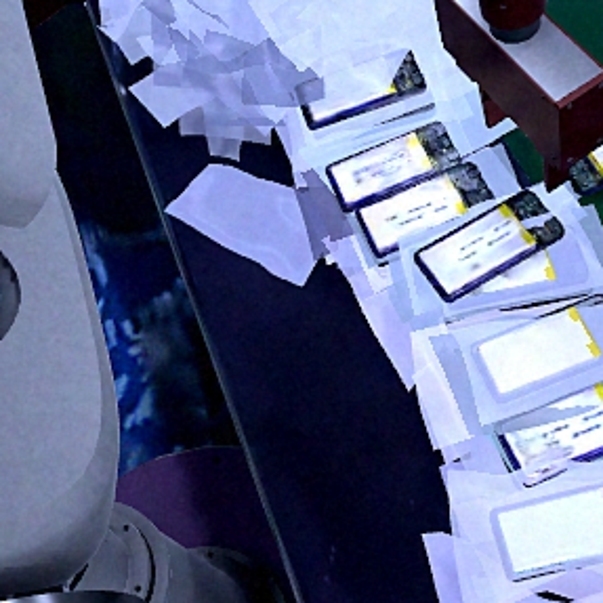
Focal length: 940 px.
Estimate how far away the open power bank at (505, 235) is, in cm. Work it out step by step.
Physical span ≈ 13.9 cm
Opposite edges: (428, 280), (549, 210)
Span in the image = √((549 − 428)² + (280 − 210)²) = 140 px
Depth = focal length × physical span ÷ span in the image = 940 × 13.9 ÷ 140 = 93.3 cm
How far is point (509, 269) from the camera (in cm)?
91.6
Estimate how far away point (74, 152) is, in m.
2.160
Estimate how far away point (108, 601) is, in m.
0.454
